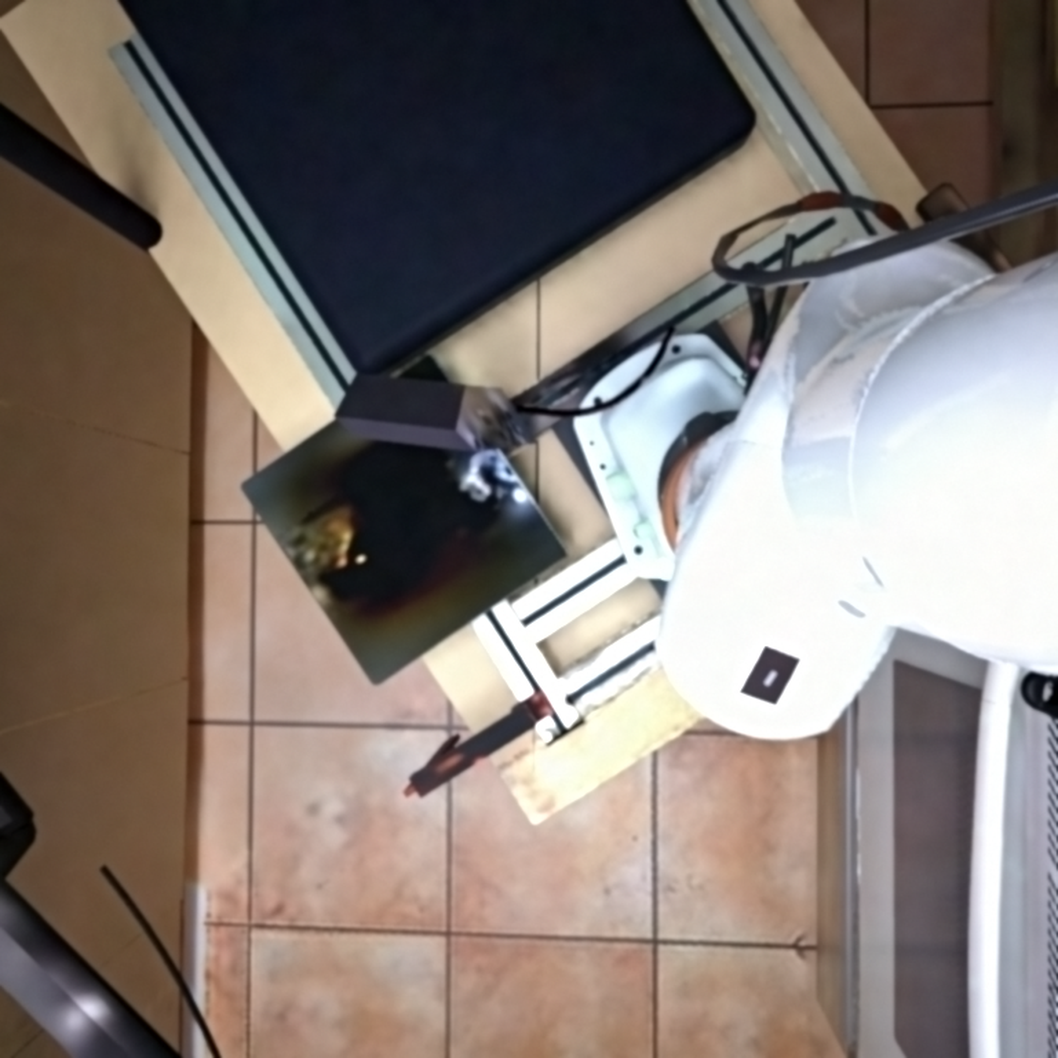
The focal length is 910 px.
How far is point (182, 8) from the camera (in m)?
0.747
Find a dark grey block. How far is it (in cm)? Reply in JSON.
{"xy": [394, 405], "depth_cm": 65.3}
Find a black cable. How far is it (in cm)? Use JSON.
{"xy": [554, 413], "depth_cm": 61.8}
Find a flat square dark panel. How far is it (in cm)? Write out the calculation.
Position in the image: (449, 517)
Edges: (306, 586), (502, 453)
Span in pixels = √((502 − 306)² + (586 − 453)²) = 237 px
True span ≈ 20.1 cm
Depth = focal length × true span / span in pixels = 910 × 20.1 / 237 = 77.2 cm
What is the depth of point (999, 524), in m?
0.187
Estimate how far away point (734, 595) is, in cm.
40.4
